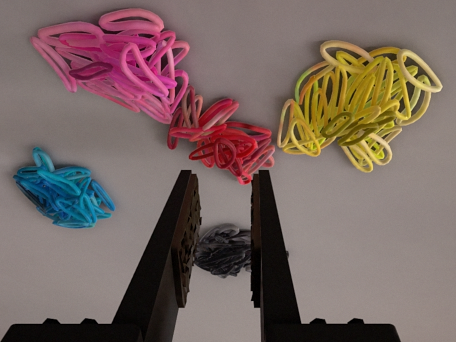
required jaw opening for the red band @ (x=233, y=157) (centimeters) ... 1
the red band @ (x=233, y=157) camera depth (centimeters) ... 18
distance from camera to the dark magenta rubber band @ (x=72, y=71) (centimeters) ... 16
